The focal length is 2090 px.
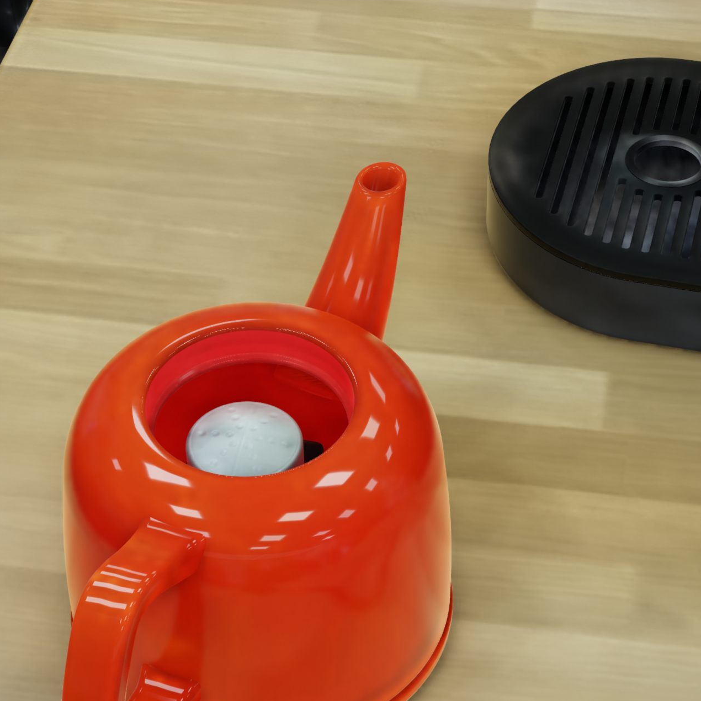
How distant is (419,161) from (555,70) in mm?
75

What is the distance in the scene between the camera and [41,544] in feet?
2.013

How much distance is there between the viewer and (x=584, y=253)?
0.660 meters

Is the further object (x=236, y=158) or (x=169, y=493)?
(x=236, y=158)

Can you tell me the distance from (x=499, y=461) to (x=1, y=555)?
152mm

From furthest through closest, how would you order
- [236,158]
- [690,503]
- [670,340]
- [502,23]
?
[502,23] > [236,158] > [670,340] > [690,503]

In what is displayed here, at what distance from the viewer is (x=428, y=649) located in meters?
0.565

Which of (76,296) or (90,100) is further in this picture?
(90,100)

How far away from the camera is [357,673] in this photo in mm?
542

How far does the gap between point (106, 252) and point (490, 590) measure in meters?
0.196

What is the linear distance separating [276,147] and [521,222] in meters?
0.119

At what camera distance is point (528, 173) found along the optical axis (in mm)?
691

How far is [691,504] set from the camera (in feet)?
2.035

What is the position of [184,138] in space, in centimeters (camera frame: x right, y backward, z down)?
(-6.0, -75.7, -7.7)

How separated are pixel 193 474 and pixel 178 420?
0.269 feet

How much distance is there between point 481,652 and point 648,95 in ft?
0.823

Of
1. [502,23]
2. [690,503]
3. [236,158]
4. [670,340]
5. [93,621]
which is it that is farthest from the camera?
[502,23]

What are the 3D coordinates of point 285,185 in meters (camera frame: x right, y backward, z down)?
(-0.023, -0.736, -0.058)

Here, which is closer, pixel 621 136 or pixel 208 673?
pixel 208 673

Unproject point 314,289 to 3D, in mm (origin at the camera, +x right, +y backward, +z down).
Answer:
(-10, -588, -17)

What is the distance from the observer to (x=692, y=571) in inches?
23.67

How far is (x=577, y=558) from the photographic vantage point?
0.605 meters

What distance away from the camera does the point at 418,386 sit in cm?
55.0
